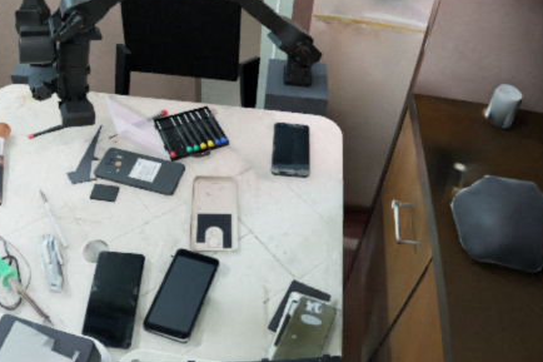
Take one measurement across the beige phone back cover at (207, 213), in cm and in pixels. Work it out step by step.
Physical size ≈ 7.9 cm
Edges: (191, 213), (237, 213)
Size in pixels = 237 − 191 = 46 px
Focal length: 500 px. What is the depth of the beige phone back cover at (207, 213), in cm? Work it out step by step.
Distance from the camera = focal length × physical size / size in pixels = 500 × 7.9 / 46 = 85.9 cm
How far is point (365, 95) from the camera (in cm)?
132.8
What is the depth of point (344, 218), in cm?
167.8
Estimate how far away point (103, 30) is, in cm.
154.3
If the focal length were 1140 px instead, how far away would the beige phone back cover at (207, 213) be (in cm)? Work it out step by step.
Distance from the camera = focal length × physical size / size in pixels = 1140 × 7.9 / 46 = 195.8 cm
